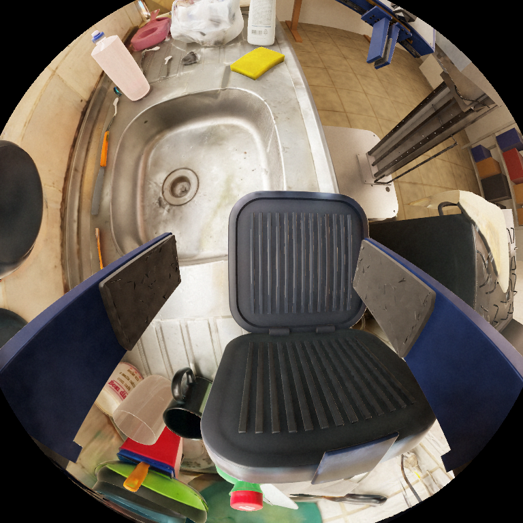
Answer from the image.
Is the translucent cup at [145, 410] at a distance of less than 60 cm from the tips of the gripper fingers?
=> Yes
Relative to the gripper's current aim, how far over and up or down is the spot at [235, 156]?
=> That's 7.4 cm to the left and 10.0 cm up.
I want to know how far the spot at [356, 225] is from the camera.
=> About 27.6 cm from the camera.
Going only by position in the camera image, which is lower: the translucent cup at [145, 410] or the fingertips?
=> In the camera image, the translucent cup at [145, 410] appears lower than the fingertips.
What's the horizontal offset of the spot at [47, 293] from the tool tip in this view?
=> 38.7 cm to the left to line up with the spot at [47, 293].
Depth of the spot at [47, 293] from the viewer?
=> 20.5 cm.
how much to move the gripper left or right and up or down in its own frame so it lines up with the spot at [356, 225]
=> The sideways and vertical offset from the gripper's axis to the spot at [356, 225] is 13.5 cm to the right and 2.0 cm down.
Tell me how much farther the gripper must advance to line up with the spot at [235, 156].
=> About 38.2 cm along the axis.
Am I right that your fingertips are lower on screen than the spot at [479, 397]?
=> No.
